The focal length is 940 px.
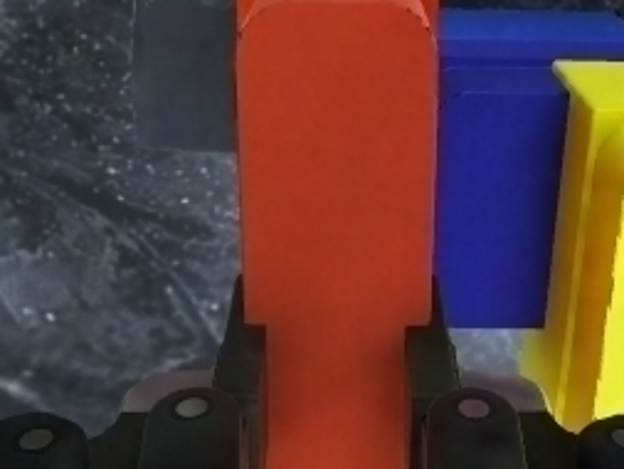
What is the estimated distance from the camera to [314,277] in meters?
0.142

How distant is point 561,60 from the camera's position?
219mm

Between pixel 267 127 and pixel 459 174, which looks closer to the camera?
pixel 267 127

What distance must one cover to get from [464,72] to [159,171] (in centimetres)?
11.8

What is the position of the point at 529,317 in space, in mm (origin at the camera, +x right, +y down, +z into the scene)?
(52, 20, 226)

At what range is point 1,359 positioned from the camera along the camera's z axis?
32.7cm

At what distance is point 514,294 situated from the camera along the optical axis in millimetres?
223

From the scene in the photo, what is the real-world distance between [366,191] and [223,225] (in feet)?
0.564

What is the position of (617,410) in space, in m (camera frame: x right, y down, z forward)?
(0.062, 0.035, 0.191)

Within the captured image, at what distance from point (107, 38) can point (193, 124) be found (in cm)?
3.6

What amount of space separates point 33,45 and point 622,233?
0.185 metres

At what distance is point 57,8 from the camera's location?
274 millimetres

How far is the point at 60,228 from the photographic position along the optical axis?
1.002 feet

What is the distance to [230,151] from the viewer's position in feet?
0.959

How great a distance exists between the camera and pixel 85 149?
29.3 centimetres

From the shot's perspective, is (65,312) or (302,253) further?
(65,312)

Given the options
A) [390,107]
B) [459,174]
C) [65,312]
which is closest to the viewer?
[390,107]
